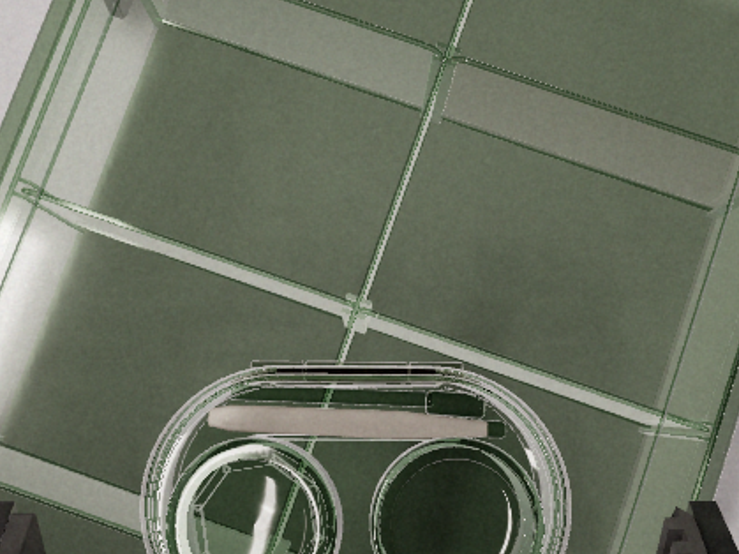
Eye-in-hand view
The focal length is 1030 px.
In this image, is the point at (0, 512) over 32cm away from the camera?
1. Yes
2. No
2. No
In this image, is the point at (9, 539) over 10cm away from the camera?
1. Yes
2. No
1. Yes
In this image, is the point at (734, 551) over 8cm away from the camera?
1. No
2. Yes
2. Yes
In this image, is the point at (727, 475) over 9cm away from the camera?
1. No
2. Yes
2. Yes
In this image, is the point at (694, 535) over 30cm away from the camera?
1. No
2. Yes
1. No
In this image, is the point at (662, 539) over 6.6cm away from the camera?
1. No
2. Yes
2. Yes
